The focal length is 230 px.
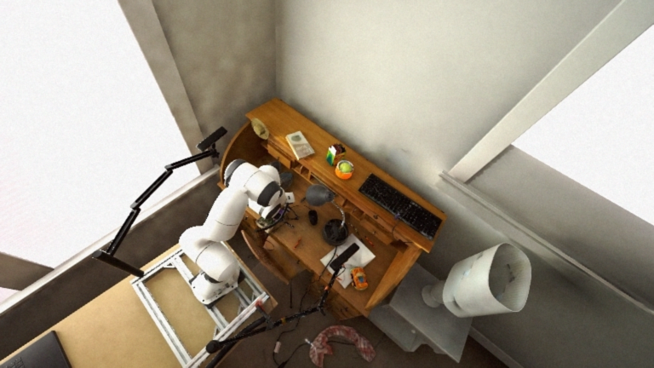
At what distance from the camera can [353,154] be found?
52.73 inches

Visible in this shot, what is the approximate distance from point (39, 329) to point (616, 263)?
2.816 meters

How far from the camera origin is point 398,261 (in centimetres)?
131.7

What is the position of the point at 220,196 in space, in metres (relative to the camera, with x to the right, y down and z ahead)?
(-0.362, 0.042, 0.780)

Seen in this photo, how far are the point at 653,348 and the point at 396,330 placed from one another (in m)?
1.275

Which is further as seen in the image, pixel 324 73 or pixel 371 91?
pixel 324 73

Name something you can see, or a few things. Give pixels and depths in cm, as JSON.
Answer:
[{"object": "black keyboard", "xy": [421, 225], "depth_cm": 113.3}, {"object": "orange toy car", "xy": [359, 279], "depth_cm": 131.4}, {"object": "dark gray desk lamp", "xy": [319, 196], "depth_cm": 118.9}, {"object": "book", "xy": [297, 138], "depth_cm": 130.6}, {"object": "brown wooden furniture", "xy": [365, 220], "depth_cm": 132.9}, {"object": "wooden desk drawer", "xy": [278, 154], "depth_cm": 149.9}]

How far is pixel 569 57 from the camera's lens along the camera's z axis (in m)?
0.675

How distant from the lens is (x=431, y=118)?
3.470 ft

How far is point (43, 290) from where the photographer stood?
1125 mm

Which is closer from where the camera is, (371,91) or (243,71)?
(371,91)

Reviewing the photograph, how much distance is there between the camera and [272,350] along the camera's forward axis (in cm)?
169.2

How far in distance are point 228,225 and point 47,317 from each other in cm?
139.7

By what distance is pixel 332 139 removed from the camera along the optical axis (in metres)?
1.378

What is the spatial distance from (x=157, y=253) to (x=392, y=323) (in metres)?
1.860

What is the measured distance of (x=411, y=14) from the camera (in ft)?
2.832

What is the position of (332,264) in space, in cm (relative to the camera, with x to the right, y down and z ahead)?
(2.5, 35.9, 102.9)

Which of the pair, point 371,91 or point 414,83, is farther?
point 371,91
